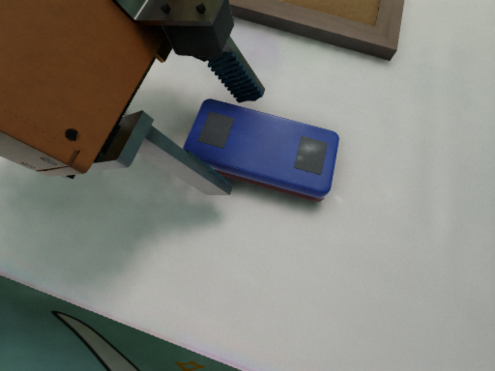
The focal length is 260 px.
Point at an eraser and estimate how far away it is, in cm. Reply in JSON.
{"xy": [242, 137], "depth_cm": 19.6}
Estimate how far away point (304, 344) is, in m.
0.168
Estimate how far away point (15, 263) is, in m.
0.177
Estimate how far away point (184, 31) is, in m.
0.111
